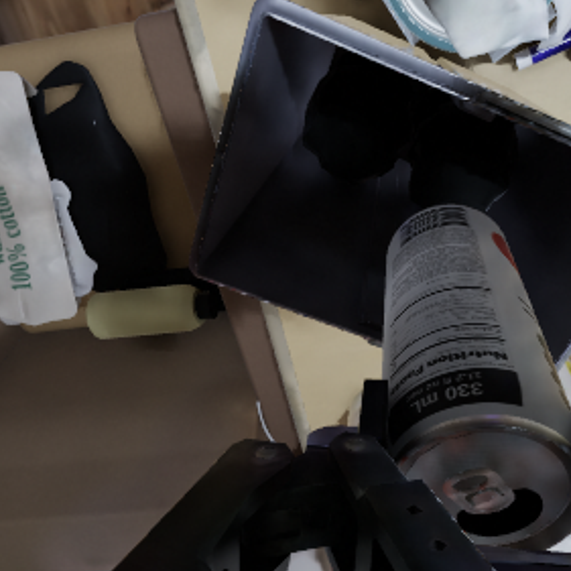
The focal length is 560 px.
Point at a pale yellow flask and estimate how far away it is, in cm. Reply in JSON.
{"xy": [133, 309], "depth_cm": 95.5}
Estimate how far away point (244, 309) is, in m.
0.824
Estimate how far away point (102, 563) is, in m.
0.899
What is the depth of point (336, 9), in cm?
55.7
